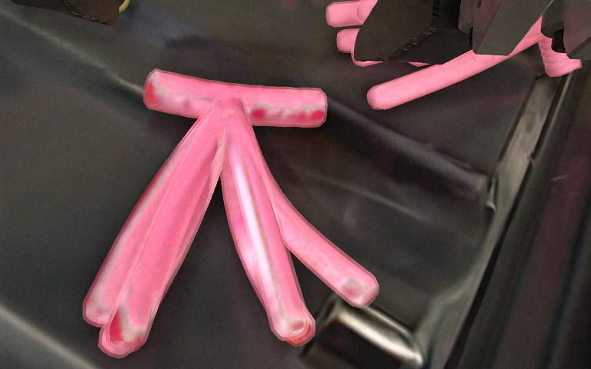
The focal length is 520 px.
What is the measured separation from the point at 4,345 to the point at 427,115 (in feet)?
0.482

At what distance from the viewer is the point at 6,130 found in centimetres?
15.2

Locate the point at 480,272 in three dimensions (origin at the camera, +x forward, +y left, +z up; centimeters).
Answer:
(15.7, -5.6, -2.7)

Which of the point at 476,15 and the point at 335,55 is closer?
the point at 476,15

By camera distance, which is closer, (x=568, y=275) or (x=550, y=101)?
(x=568, y=275)

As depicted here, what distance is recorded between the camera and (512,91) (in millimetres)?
206

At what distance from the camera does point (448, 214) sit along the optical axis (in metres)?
0.167

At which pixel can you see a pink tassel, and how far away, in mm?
(268, 244), 120 mm

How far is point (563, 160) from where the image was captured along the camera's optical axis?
19.5cm

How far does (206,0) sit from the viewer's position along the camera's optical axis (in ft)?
0.678

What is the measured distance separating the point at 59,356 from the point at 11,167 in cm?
5.7

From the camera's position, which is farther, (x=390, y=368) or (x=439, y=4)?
(x=390, y=368)

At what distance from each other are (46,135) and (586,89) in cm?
21.3

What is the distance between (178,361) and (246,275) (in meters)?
0.028

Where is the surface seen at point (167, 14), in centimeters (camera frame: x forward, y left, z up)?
(19.7, 4.8, 6.4)

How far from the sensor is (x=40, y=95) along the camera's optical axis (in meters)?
0.162

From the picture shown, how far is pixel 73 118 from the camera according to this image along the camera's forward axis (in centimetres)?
15.9

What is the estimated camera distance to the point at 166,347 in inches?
4.83
